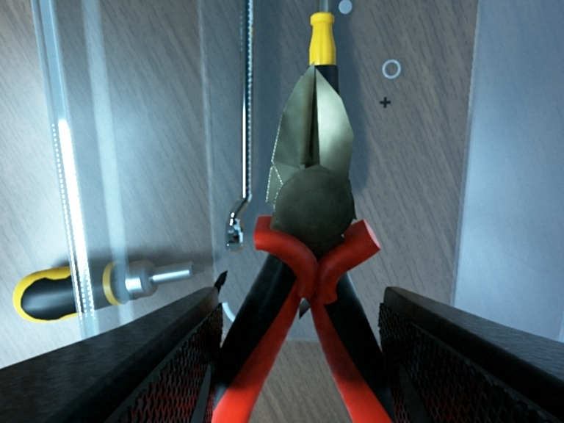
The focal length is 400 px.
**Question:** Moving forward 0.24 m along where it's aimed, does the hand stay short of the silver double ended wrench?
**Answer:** no

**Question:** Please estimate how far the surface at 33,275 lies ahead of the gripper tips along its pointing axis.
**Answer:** 0.138 m

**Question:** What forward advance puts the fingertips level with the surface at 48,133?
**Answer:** 0.168 m

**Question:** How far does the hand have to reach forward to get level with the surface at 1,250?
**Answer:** 0.164 m

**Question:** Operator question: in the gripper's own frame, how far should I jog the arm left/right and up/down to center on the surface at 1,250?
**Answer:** left by 0.190 m, down by 0.063 m

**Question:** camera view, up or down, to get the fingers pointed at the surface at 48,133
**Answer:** up

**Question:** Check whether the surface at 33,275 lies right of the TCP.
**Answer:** no

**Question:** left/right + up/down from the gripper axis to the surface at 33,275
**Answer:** left by 0.155 m, down by 0.068 m

